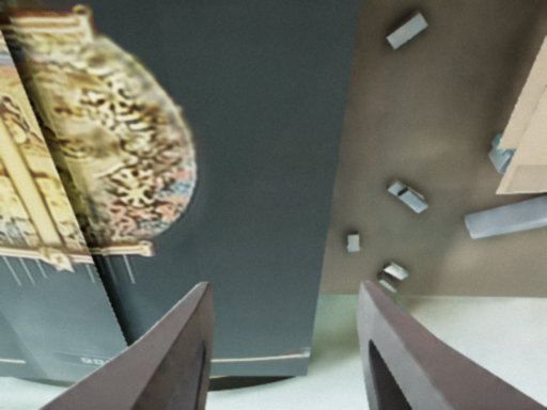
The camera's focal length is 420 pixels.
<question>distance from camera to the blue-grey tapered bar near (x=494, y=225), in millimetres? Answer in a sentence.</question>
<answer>The distance between the lens and the blue-grey tapered bar near (x=494, y=225) is 325 millimetres.</answer>
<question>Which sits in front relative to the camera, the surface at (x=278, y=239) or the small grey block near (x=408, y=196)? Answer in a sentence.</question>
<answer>Comparing the surface at (x=278, y=239) with the small grey block near (x=408, y=196), the nearer to the camera is the surface at (x=278, y=239).</answer>
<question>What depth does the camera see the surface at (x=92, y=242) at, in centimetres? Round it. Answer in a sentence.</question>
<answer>The surface at (x=92, y=242) is at a depth of 22 centimetres.</answer>
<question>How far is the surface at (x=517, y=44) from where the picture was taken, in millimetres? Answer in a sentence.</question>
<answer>The range from the camera to the surface at (x=517, y=44) is 245 millimetres.</answer>
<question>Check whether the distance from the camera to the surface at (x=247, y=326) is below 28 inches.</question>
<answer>yes</answer>
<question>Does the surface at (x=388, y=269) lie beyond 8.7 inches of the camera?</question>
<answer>yes</answer>
